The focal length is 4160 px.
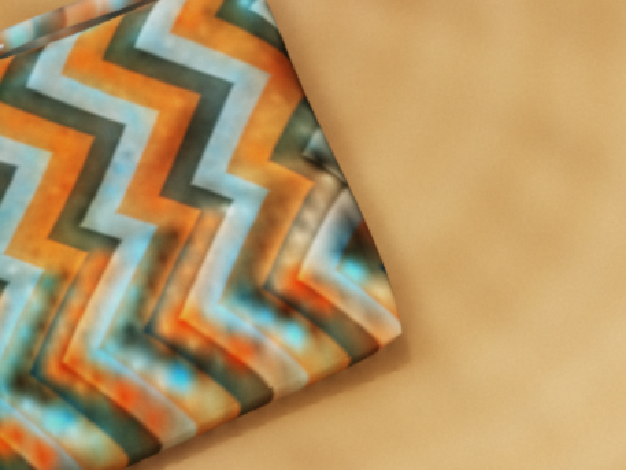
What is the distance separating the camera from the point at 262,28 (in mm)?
758

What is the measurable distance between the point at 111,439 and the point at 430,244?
0.248 feet

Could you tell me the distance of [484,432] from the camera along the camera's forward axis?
0.749 meters

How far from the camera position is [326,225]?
0.744m

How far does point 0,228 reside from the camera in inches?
28.80

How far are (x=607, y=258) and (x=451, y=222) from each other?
0.030 metres

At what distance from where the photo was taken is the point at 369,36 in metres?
0.776

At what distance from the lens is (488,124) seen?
0.773 m

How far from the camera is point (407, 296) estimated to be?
75.6 cm

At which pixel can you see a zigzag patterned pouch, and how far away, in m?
(202, 282), 0.734 m

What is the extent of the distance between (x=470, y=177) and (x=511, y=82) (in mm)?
22

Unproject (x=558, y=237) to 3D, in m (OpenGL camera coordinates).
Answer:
(0.045, -0.001, -0.767)

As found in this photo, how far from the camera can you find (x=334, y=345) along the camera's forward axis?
2.423 ft

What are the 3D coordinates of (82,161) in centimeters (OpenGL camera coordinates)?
(-4.1, 1.3, -74.0)
